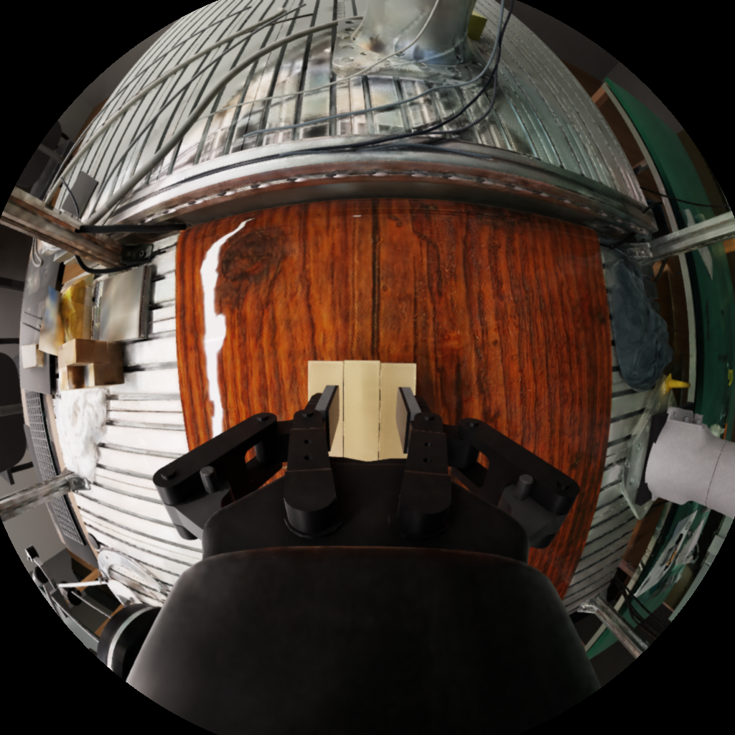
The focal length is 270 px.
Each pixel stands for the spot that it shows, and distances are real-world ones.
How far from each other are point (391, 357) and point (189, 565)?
464 mm

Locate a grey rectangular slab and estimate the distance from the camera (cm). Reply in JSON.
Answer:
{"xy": [121, 301], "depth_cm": 26.2}

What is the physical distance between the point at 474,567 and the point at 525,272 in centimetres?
35.3

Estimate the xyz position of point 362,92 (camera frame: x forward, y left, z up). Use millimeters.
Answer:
(206, 6, 326)

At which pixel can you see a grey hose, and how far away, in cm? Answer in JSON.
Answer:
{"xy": [184, 130], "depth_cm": 17.8}

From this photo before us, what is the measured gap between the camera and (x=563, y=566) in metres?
0.308

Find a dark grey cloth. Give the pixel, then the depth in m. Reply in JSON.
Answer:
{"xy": [652, 350], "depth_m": 0.253}

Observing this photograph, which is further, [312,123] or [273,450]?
[312,123]

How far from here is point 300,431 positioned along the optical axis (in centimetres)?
8.9

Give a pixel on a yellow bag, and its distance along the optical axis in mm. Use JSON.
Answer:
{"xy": [61, 321], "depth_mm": 234}

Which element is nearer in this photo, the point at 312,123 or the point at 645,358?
the point at 312,123

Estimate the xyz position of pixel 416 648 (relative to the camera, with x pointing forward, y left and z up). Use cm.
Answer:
(1.3, -0.4, -2.3)

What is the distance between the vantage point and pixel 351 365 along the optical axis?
0.605ft

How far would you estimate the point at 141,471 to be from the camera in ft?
0.948

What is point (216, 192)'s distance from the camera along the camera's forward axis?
226 mm

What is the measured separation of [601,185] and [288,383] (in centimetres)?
49.3

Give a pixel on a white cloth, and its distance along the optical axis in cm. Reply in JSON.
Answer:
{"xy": [71, 413], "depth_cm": 27.1}

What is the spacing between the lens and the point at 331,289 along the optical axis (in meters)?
0.285

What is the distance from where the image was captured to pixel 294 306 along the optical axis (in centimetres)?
28.5

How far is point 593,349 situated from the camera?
295 millimetres

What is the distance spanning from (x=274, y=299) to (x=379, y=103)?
0.265m

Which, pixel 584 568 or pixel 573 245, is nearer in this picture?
pixel 573 245
